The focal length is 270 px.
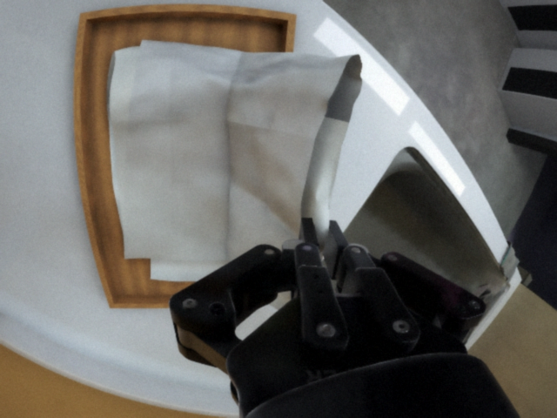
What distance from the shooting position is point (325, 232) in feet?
0.520

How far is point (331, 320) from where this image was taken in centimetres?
7.6

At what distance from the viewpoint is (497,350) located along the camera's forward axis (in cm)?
68.3

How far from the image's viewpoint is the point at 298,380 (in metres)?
0.062

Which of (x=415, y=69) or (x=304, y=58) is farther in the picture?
(x=415, y=69)

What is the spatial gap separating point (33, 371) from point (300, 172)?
479mm

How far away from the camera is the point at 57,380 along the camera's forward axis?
256 millimetres

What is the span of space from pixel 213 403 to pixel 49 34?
0.607m

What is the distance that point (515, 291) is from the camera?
2.395 ft

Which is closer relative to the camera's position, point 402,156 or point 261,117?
point 261,117

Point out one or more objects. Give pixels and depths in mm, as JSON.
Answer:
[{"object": "wooden tray wall", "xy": [78, 120], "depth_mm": 194}, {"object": "white paper towel", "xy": [204, 155], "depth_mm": 246}]

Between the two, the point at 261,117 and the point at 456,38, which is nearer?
the point at 261,117

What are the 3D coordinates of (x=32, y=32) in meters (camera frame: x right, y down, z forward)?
(-0.263, -0.188, 0.155)

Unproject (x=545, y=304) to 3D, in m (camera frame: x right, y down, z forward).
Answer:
(0.986, 0.352, 0.597)

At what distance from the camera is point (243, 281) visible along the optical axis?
0.102m

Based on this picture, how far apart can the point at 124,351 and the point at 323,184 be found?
0.402m

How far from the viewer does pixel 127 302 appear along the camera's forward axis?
0.281 metres

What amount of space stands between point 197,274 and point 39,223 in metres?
0.213
